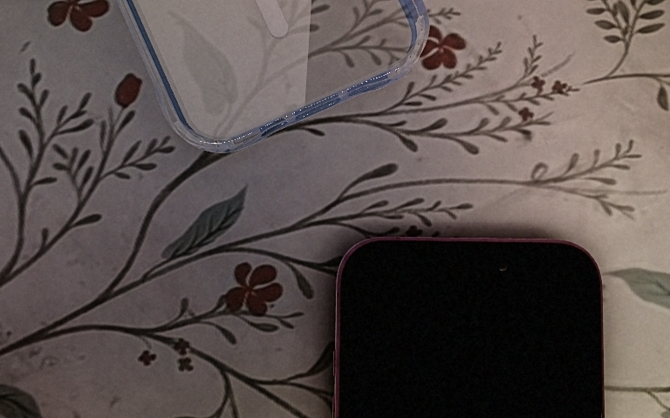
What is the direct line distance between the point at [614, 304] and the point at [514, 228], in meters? ~0.036 m
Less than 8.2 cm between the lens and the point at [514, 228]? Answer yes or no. no
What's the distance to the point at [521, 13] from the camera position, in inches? Roughly 6.9 in from the viewpoint.
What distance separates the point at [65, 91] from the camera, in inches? Its depth is about 6.5 in.
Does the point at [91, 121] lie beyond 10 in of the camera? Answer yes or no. no
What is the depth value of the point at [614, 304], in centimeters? 16.9 cm from the camera.
